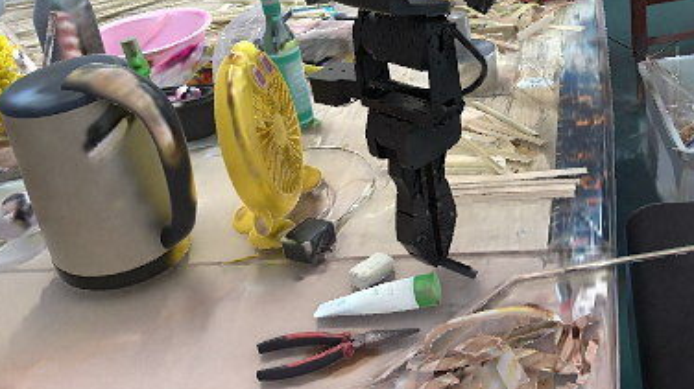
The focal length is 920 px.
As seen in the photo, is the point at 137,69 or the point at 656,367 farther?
the point at 656,367

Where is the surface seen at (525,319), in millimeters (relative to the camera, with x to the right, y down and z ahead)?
(171, 121, 876)

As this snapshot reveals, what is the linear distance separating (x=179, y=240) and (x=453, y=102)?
0.389 meters

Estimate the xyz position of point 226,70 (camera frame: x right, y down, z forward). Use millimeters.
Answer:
(-133, -136, 1036)

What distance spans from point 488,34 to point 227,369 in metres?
0.870

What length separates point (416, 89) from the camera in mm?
870

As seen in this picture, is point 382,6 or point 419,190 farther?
point 419,190

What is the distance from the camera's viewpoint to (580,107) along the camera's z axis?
4.198ft

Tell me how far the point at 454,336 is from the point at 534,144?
1.320 ft

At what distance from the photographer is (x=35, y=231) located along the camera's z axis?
4.084 ft

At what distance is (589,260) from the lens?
96.0 centimetres

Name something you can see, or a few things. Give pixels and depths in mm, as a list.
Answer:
- yellow desk fan (246, 107): 1019 mm
- electric kettle (135, 172): 1038 mm

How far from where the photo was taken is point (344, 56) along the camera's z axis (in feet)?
5.092

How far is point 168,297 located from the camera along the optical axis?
104.8 centimetres

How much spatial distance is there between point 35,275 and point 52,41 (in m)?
0.299

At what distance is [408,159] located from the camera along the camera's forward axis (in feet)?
2.874

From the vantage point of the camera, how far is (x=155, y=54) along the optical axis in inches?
60.93

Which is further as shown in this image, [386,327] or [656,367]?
[656,367]
